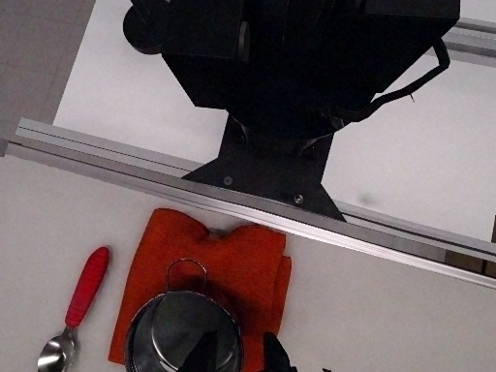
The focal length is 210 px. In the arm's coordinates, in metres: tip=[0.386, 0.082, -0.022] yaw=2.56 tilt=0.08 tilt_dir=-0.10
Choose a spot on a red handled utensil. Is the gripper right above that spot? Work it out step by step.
Red handled utensil: at (60, 355)
Where the gripper would land: (242, 328)
Error right in the image ~ -0.190 m
Error up in the image ~ -0.037 m
Image right, in the arm's axes = (cos(yaw), sin(yaw)) = (cos(2.56), sin(2.56)) = (-0.836, 0.549)
Image up, in the arm's axes = (-sin(yaw), cos(yaw)) = (-0.549, -0.836)
Move = error right * image right + error up * image up = -0.190 * (-0.836, 0.549) + (-0.037) * (-0.549, -0.836) = (0.179, -0.073) m
New position = tip + move = (0.386, 0.082) + (0.179, -0.073) = (0.565, 0.009) m
Distance to move = sqrt(0.179**2 + (-0.073)**2) = 0.193 m
Lined up (within 0.02 m)? 0.193 >= 0.02, so no
